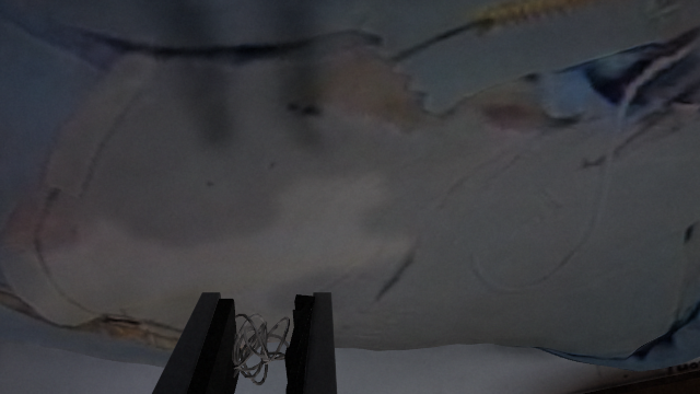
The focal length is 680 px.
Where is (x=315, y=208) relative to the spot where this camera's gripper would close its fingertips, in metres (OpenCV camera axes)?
(0.008, -0.026, 0.034)

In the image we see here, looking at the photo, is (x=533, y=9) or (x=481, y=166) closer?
(x=533, y=9)

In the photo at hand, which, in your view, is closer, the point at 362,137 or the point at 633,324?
the point at 362,137

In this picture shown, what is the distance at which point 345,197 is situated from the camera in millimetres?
176

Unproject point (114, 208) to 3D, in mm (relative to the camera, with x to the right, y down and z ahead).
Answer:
(-62, 3, 178)

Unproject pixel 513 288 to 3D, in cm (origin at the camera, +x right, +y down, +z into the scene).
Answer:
(4.6, 2.6, 19.2)

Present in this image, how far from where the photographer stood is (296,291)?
0.20 metres

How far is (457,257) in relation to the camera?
0.19 metres

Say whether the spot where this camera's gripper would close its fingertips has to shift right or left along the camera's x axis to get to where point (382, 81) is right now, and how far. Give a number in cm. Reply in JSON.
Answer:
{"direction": "right", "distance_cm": 2.5}

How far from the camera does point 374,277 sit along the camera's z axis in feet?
0.64

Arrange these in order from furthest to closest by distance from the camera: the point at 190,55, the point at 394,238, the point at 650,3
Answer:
the point at 394,238
the point at 190,55
the point at 650,3

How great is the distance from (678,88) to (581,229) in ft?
0.15

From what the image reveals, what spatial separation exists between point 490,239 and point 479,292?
2.0cm

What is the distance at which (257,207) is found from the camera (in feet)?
0.58

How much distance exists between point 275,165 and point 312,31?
0.04 metres

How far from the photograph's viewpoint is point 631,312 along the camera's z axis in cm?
18.8

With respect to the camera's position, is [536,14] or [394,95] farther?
[394,95]

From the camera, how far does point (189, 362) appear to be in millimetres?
119

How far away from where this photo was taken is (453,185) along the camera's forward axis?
0.17 m

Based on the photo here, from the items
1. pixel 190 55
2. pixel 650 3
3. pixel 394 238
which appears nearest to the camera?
pixel 650 3

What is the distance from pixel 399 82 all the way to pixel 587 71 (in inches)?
1.63

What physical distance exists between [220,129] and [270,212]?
27 millimetres

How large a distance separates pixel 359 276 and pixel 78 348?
0.313 feet

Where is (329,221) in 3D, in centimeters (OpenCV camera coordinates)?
(-0.5, 0.7, 18.1)

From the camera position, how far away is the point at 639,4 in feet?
0.44

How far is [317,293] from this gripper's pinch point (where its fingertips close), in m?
0.01
